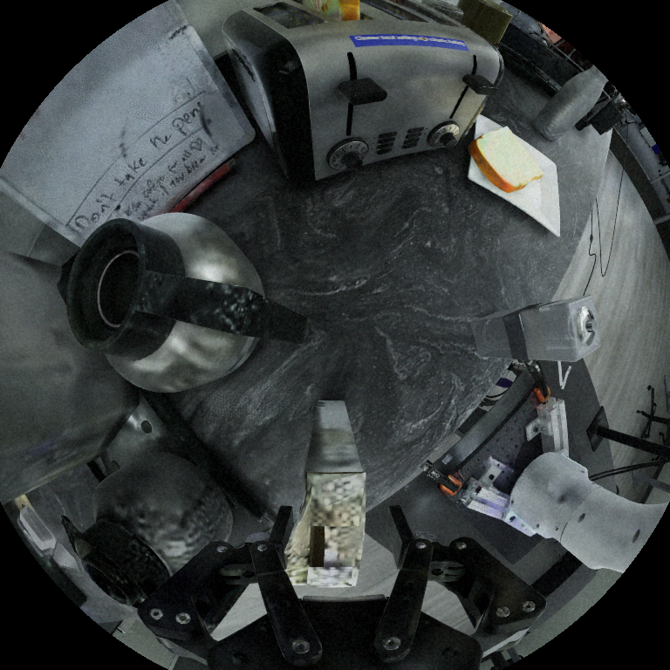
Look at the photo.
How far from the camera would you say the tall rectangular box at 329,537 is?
11.0 centimeters.

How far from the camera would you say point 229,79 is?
23.8 centimeters.

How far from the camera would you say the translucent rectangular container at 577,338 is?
13.0 centimeters.

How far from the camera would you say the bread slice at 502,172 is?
26.0 centimeters.

